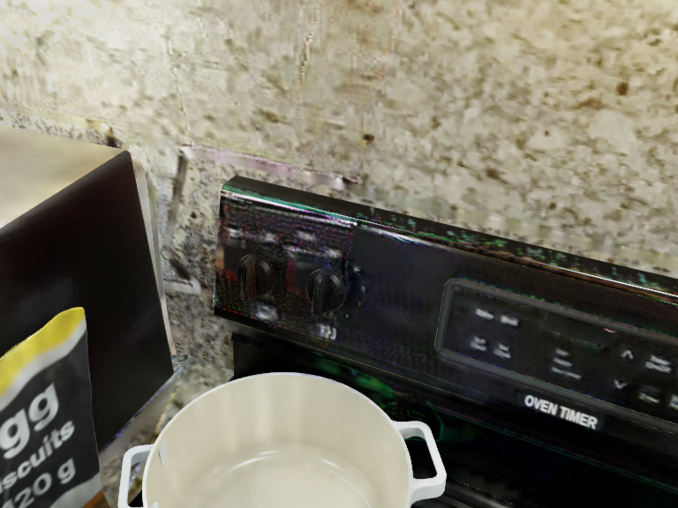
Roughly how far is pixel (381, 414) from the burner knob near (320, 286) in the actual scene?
145 mm
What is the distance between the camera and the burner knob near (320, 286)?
684 mm
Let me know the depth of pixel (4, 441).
635 mm
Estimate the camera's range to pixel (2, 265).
685 mm
